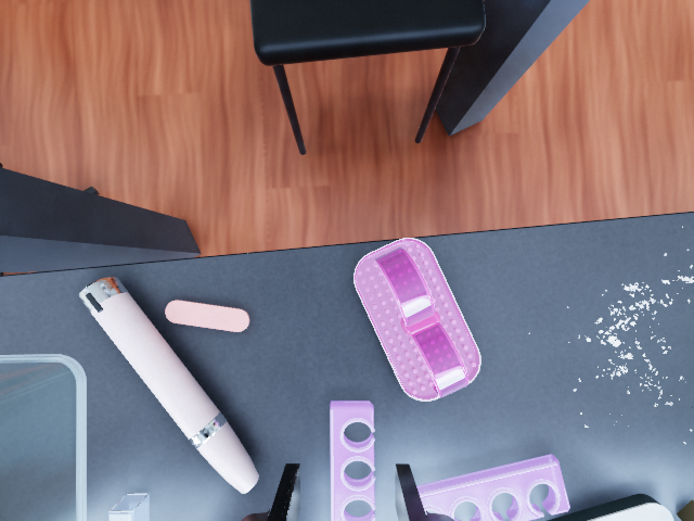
(1) Estimate, in the real 3D scene, the distance from the pink nail brush at <426, 306> to the small pink buffer file at <207, 320>. In m, please.
Solution: 0.124
(2) Which is farther from the spot the photo was taken from, the spot at <418, 22> or the spot at <676, 411>?
Solution: spot at <418, 22>
(3) Distance from camera: which is greater, the pink nail brush at <426, 306> or the purple toe separator at <363, 414>?
Solution: purple toe separator
(4) the depth at the small pink buffer file at <207, 320> in m?
Solution: 0.174
(5) What's the distance between the purple toe separator at <363, 414> and the spot at <537, 372> in m?
Solution: 0.103
(6) Tell me the distance from the viewpoint to the spot at <390, 475>. In m, please.
Solution: 0.173
(7) Depth-wise, the spot at <419, 449> or the spot at <511, 111>: which comes first?
Solution: spot at <419, 449>
